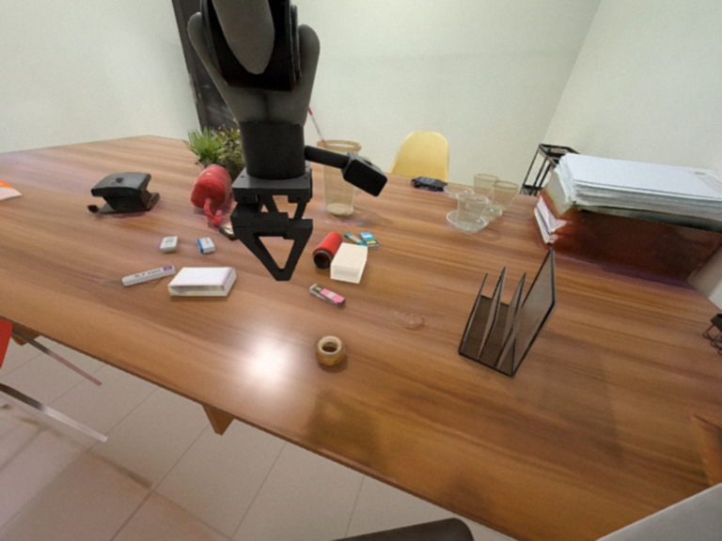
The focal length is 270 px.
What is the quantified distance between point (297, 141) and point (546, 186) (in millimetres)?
913

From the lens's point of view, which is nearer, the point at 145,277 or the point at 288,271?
the point at 288,271

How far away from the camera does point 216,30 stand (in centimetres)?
16.3

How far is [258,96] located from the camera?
215 mm

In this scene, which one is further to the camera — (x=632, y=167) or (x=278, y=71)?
(x=632, y=167)

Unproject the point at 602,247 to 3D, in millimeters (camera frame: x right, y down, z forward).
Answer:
(624, -60, 698)

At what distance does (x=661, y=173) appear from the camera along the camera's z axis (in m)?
0.692

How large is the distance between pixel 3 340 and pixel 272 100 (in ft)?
3.652

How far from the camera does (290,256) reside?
26.4 centimetres

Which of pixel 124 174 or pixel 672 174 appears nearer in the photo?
pixel 672 174

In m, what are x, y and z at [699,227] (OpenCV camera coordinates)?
(0.770, -0.097, 0.612)

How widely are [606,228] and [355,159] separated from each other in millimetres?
749

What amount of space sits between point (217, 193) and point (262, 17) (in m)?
0.716

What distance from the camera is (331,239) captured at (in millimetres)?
616

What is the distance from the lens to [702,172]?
2.285 feet

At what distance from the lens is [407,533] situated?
66.2 cm

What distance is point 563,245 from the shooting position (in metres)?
0.728
